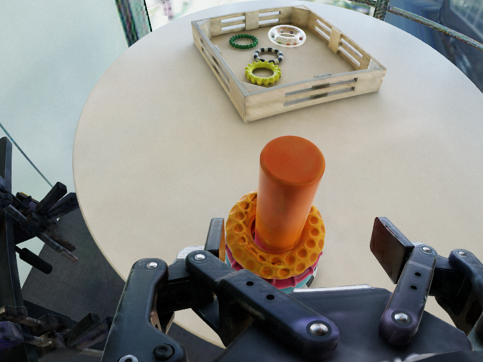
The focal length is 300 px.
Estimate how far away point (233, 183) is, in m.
0.394
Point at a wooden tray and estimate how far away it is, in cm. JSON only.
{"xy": [303, 77], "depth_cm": 50.3}
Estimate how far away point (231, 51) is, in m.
0.548
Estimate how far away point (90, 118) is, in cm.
46.9
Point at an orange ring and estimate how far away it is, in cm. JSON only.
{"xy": [242, 220], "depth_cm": 25.3}
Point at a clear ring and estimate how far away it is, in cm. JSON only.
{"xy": [300, 39], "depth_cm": 54.4}
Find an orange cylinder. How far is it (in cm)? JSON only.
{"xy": [285, 165], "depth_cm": 16.7}
